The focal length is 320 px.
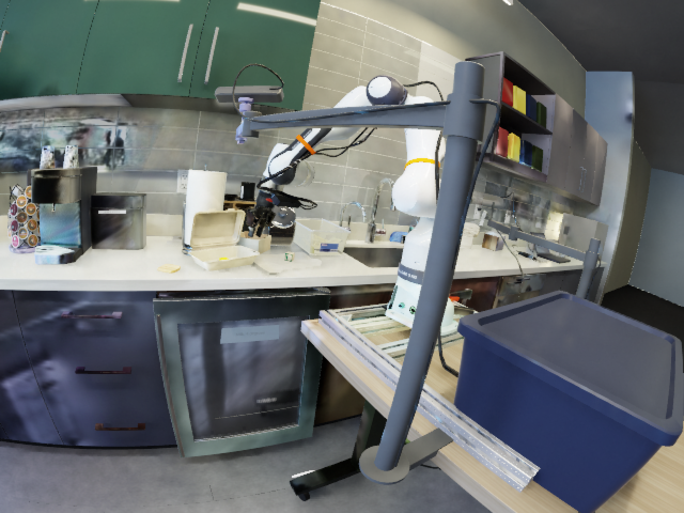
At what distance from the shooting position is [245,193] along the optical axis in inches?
55.66

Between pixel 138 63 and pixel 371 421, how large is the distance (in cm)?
153.2

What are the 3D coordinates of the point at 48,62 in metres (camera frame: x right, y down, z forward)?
(-1.071, -0.708, 0.668)

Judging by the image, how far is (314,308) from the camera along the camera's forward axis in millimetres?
1117

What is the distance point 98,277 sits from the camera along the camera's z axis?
31.45 inches

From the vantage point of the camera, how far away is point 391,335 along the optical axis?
850mm

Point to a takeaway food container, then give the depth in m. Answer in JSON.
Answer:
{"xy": [215, 224], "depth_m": 1.147}

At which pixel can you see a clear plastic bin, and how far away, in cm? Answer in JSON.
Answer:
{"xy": [311, 238], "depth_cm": 137.2}

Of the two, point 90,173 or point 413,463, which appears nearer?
point 413,463

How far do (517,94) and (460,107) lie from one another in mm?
2072

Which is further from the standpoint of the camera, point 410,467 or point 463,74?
point 410,467

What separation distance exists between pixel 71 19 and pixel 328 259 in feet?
4.87

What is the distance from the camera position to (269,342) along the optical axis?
42.69 inches

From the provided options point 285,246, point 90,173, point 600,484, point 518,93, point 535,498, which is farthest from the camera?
point 518,93

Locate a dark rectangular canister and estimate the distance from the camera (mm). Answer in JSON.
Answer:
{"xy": [122, 236], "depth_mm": 1067}

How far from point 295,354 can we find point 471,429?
0.80m

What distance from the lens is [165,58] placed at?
893 mm

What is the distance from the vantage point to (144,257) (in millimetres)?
1050

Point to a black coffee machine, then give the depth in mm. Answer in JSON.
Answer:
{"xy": [72, 219], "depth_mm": 885}

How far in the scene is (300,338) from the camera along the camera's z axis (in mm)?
1138

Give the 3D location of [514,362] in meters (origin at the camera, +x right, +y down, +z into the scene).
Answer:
(0.244, 0.150, 0.394)
